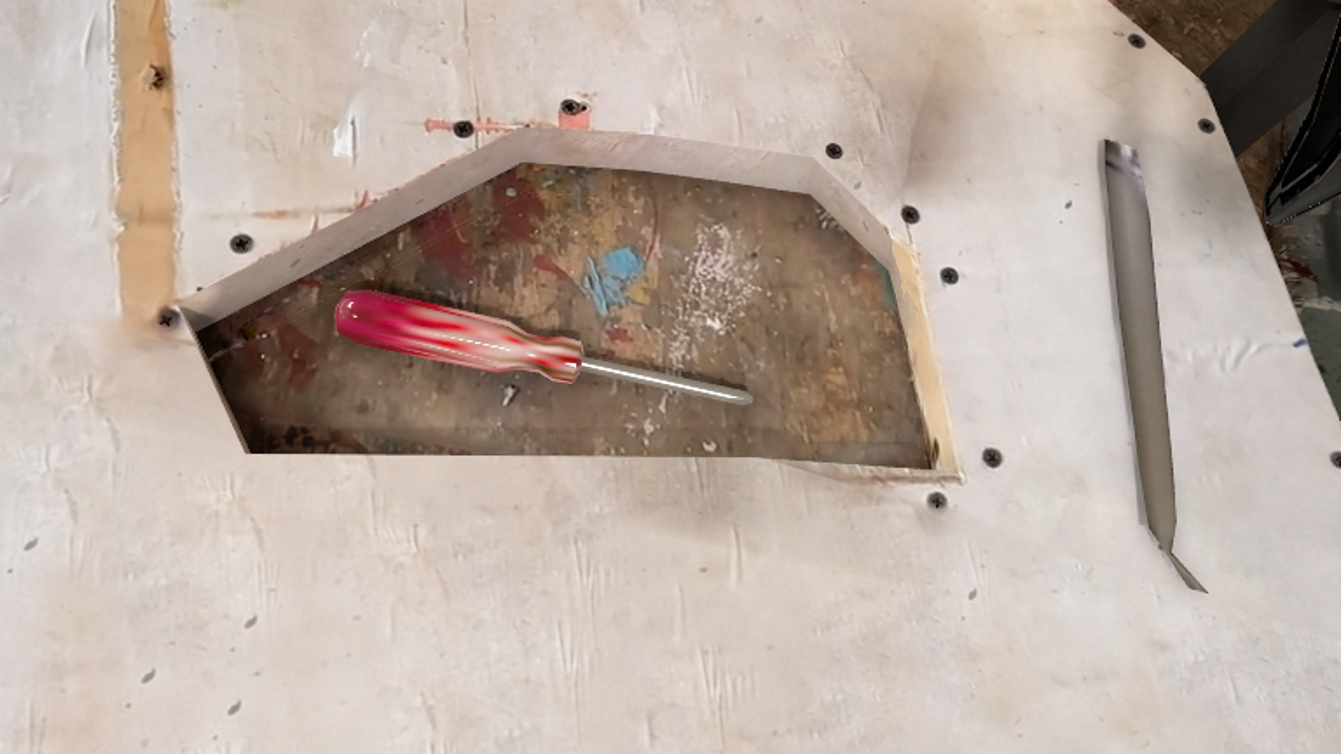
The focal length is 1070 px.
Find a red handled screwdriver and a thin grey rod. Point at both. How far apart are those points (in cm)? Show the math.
Red handled screwdriver: pixel (561, 360), depth ≈ 42.5 cm
Thin grey rod: pixel (1132, 219), depth ≈ 47.8 cm
Gap in the image plane ≈ 25.7 cm
Depth gap = 47.8 − 42.5 = 5.3 cm
Total distance = √(gap in the image plane² + depth gap²) = √(25.7² + 5.3²) = 26.2 cm
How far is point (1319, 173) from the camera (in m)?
0.357
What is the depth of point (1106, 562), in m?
0.422
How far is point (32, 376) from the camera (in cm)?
37.6
